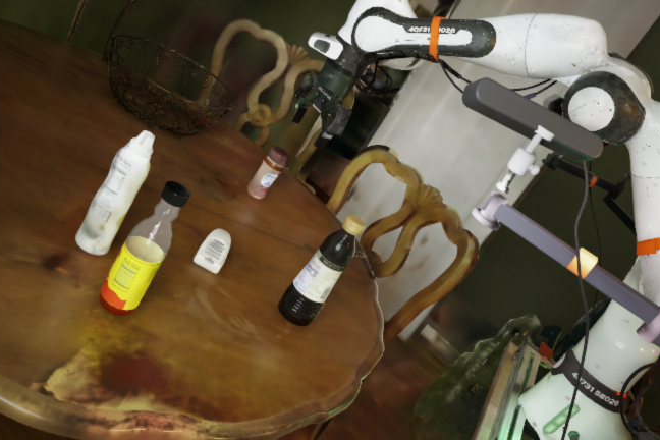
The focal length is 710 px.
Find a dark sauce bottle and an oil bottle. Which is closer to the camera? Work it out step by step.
Dark sauce bottle: at (323, 266), depth ≈ 116.6 cm
Oil bottle: at (147, 259), depth ≈ 94.5 cm
Depths: 94.5 < 116.6
Closer to the camera: oil bottle
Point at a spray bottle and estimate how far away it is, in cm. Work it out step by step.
Location: (107, 217)
Edges: (86, 252), (148, 131)
Size in the image = √((148 − 86)² + (252 − 131)²) = 136 px
Physical size ≈ 20.8 cm
Depth = focal length × physical size ÷ size in the image = 710 × 20.8 ÷ 136 = 108.6 cm
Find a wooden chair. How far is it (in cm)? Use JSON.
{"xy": [429, 209], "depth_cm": 169.5}
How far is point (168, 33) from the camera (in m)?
3.070
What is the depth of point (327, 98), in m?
1.445
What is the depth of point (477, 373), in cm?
214.1
